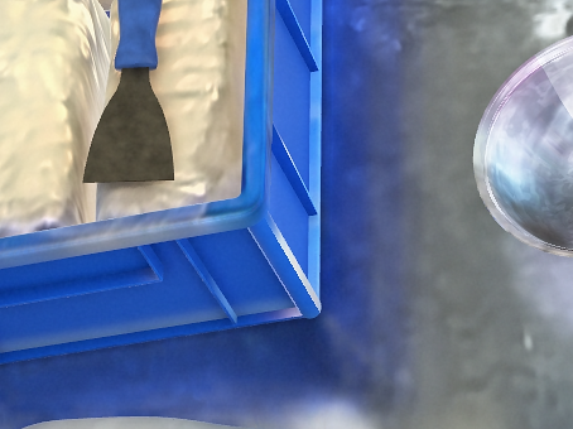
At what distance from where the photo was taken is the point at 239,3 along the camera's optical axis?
209.7 centimetres

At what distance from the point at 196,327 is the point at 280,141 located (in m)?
0.152

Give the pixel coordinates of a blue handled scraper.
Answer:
(131, 157)

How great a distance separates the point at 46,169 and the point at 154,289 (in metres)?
0.116

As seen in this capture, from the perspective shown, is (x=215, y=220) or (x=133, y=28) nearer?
(x=215, y=220)

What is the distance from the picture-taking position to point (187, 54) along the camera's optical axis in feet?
6.829

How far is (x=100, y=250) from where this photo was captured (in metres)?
1.973

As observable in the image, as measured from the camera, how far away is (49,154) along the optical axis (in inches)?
81.70

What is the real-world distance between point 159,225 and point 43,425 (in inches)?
6.68

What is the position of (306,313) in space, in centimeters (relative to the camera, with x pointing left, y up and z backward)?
(-1.3, -6.8, -204.5)

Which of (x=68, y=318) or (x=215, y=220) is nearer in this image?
(x=215, y=220)

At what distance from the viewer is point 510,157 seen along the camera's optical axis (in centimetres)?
203.8

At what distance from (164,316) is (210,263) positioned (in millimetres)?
78

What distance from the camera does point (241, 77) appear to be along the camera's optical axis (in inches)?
81.27

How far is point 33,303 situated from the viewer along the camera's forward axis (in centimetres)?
205.6

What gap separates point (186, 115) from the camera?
205.5 cm

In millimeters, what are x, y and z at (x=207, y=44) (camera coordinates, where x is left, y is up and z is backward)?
(55, 118, -2079)
